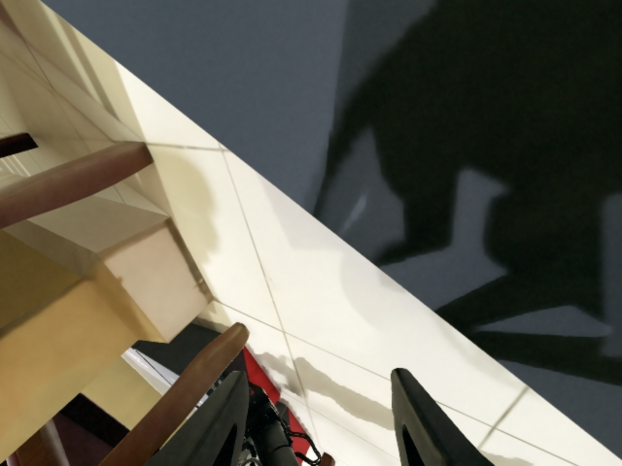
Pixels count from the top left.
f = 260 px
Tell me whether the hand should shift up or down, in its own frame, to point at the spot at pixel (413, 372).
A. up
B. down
B. down
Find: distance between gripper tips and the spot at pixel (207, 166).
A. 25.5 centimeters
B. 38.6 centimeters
A. 25.5 centimeters
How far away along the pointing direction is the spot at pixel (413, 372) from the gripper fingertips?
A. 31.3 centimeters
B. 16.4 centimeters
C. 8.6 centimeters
B. 16.4 centimeters
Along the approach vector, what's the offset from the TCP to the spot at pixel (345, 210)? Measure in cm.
1.1 centimeters
